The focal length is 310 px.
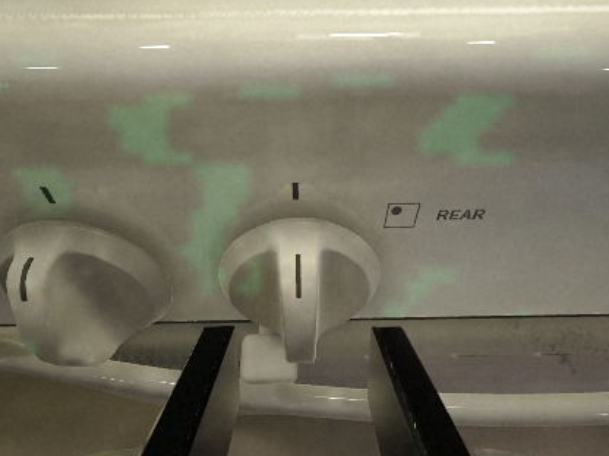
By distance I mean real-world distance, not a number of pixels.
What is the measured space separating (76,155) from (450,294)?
5.35 inches

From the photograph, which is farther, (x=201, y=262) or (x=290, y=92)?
(x=201, y=262)

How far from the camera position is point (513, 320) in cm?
17.0

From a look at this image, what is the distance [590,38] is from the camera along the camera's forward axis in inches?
2.65

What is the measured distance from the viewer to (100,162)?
0.09 meters

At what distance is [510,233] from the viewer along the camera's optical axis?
10.5 cm

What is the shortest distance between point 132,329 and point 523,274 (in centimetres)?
14.9

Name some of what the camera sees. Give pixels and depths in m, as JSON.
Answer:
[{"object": "stove knob", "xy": [302, 290], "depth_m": 0.084}]

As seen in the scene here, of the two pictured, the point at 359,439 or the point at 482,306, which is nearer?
the point at 482,306

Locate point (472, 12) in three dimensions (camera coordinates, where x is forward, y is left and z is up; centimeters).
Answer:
(7.3, -4.0, 5.2)

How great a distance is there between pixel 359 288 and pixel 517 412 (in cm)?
12.2

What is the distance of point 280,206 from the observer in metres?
0.10

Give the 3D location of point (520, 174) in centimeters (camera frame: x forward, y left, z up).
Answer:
(9.0, -6.3, 1.6)

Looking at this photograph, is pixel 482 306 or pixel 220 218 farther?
pixel 482 306

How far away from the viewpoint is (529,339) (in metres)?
0.20

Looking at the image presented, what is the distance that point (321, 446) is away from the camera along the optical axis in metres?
0.79

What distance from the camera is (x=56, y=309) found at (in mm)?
89

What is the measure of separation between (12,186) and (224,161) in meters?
0.06
